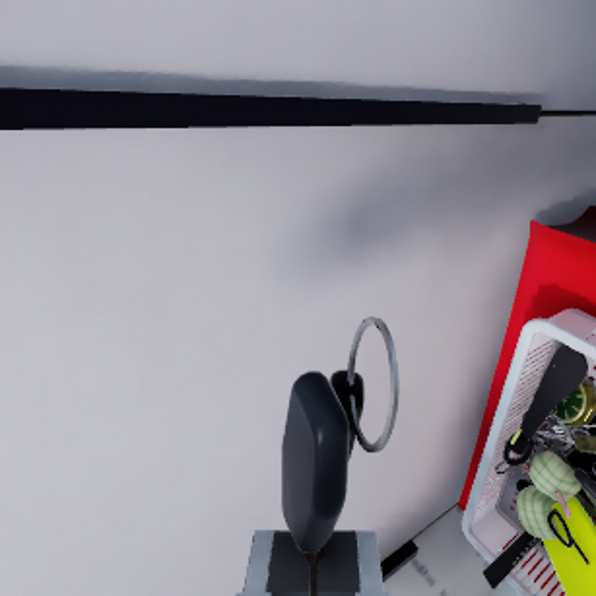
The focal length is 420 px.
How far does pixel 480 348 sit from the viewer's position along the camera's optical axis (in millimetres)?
370

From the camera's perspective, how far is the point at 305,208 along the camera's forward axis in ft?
0.659

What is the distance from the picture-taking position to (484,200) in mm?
275

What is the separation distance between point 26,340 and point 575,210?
0.409 metres

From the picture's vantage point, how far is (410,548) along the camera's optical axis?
0.469 metres

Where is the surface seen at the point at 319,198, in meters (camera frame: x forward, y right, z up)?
(0.202, 0.012, 0.052)

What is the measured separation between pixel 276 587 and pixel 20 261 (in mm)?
127

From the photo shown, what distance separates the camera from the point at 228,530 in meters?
0.288

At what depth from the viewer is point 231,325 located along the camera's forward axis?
0.693 feet

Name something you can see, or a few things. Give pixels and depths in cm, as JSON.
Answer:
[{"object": "keychain", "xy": [585, 591], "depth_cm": 32.1}]

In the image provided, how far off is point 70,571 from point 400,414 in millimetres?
227

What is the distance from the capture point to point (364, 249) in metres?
0.235

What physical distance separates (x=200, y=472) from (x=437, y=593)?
1.816 feet

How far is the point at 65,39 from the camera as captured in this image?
0.125 metres

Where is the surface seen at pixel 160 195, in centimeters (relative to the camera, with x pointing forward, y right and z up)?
(16.3, -5.1, 4.2)
